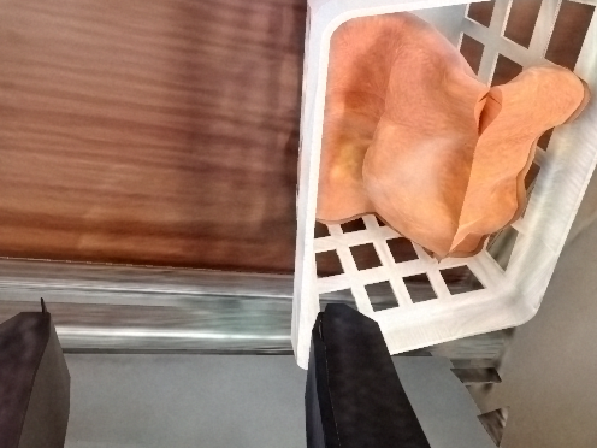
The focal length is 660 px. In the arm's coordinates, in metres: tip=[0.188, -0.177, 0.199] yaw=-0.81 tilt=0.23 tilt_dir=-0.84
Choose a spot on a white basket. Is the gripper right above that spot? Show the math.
White basket: pixel (575, 161)
Going straight down, the gripper lands at: (119, 36)
Gap right in the image ~ 0.145 m
Gap up in the image ~ -0.036 m
Image right, in the arm's axes = (cos(yaw), sin(yaw)) = (cos(-0.81), sin(-0.81)) = (0.689, -0.724)
Image up, in the arm's axes = (-sin(yaw), cos(yaw)) = (0.724, 0.689)
Move = gap right * image right + gap up * image up = 0.145 * (0.689, -0.724) + (-0.036) * (0.724, 0.689) = (0.074, -0.130) m
New position = tip + move = (0.188, -0.177) + (0.074, -0.130) = (0.262, -0.307) m
Length of the move = sqrt(0.074**2 + (-0.130)**2) = 0.150 m
Lined up (within 0.02 m)? 0.150 >= 0.02, so no
